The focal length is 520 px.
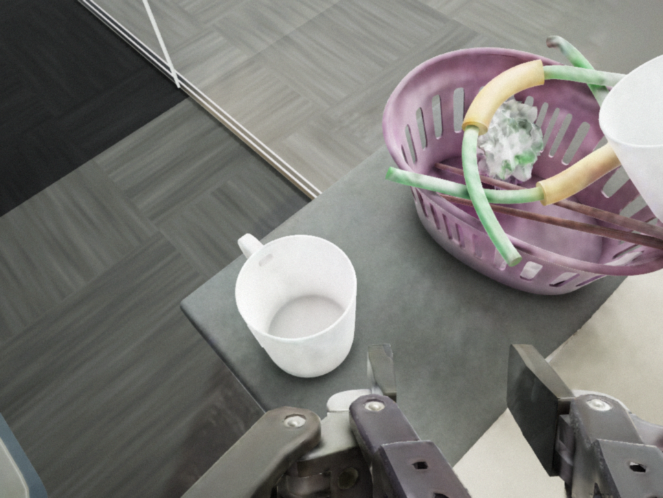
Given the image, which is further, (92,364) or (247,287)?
(92,364)

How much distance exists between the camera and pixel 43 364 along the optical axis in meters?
1.01

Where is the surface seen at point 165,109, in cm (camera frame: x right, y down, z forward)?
(-43.3, -36.4, 135.2)

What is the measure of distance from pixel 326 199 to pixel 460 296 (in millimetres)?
141

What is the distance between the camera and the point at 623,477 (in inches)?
3.48

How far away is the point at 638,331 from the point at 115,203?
111.1 cm

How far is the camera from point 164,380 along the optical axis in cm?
97.8

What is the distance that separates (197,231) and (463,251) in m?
0.85

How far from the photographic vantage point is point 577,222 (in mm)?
346

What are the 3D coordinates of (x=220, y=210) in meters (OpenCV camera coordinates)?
(-0.252, -0.087, 1.174)

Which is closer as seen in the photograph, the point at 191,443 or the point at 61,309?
the point at 191,443

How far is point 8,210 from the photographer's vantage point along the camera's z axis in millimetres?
1211

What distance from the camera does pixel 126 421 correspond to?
94.3 cm

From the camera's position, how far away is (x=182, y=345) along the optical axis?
39.82 inches

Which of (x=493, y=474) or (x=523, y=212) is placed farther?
(x=523, y=212)

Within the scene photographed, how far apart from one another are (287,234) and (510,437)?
0.23 metres

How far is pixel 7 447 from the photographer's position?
20.1 centimetres
